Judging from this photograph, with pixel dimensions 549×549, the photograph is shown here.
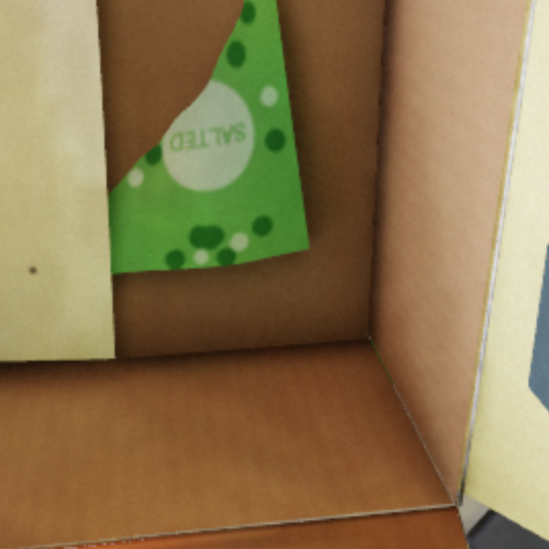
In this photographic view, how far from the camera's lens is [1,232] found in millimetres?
299

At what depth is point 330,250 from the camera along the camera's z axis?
1.097 ft

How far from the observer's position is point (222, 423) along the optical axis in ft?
0.986

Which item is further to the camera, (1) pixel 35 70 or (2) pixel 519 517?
(1) pixel 35 70

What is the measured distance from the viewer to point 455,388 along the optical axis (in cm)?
25.4

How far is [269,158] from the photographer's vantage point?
0.304 meters

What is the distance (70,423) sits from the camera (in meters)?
0.301

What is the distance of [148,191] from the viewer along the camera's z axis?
30.8 cm

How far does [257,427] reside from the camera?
298 millimetres

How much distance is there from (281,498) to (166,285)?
10.8 centimetres

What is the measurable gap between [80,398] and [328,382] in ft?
0.330

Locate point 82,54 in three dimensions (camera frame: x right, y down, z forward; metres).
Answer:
(-0.066, -0.074, 0.282)

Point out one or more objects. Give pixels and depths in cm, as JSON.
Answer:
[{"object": "green snack bag", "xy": [205, 218], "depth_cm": 31.0}, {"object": "cream speckled scrap", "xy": [23, 255], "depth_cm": 30.5}]

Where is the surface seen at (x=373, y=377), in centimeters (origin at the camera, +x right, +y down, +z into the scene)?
(4.1, 4.3, 33.0)

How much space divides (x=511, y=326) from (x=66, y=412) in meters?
0.172

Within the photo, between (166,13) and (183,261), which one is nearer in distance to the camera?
(166,13)

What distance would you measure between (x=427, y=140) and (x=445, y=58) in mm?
29

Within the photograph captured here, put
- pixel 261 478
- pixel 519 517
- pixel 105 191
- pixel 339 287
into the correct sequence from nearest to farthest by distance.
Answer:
pixel 519 517, pixel 261 478, pixel 105 191, pixel 339 287
